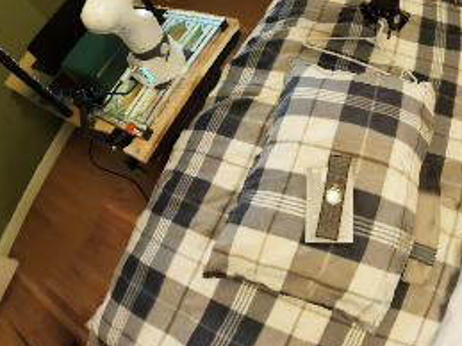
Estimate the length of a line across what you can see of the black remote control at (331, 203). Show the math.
Real span ≈ 18.5 cm
Edges: (326, 238), (340, 155)
Apparent span = √((340 − 326)² + (238 − 155)²) = 84 px
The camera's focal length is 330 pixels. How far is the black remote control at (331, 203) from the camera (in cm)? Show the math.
Depth = focal length × real span / apparent span = 330 × 18.5 / 84 = 72.7 cm
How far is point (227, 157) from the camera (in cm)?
98.5
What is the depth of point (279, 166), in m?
0.793
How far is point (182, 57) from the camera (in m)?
1.001
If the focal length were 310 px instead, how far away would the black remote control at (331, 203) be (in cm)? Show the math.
Depth = focal length × real span / apparent span = 310 × 18.5 / 84 = 68.3 cm
